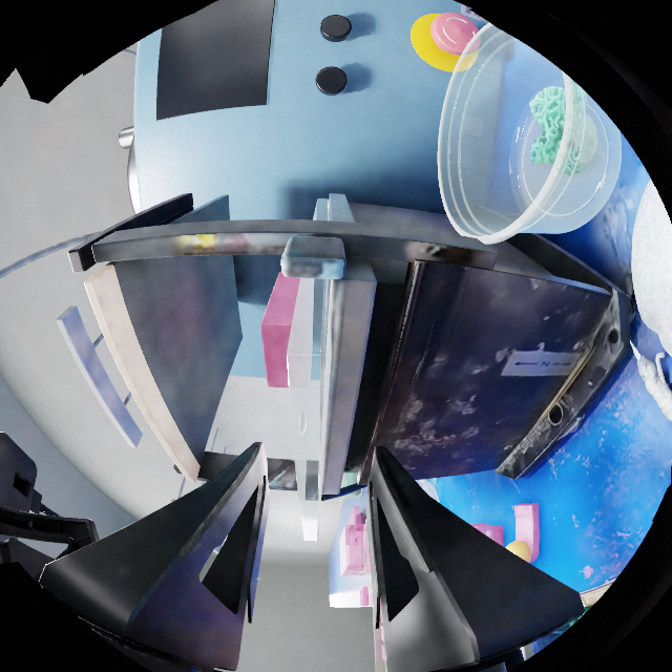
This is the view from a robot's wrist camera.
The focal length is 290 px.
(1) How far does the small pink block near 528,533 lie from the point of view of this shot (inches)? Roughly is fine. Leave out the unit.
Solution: 5
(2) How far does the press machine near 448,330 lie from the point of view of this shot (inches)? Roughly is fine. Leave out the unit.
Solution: 4
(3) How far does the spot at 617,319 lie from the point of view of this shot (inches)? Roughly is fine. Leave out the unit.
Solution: 3
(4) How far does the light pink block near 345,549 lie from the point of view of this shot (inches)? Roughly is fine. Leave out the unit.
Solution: 19
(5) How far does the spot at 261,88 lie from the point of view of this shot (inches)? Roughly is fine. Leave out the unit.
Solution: 6
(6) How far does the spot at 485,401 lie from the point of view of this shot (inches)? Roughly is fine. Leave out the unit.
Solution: 5
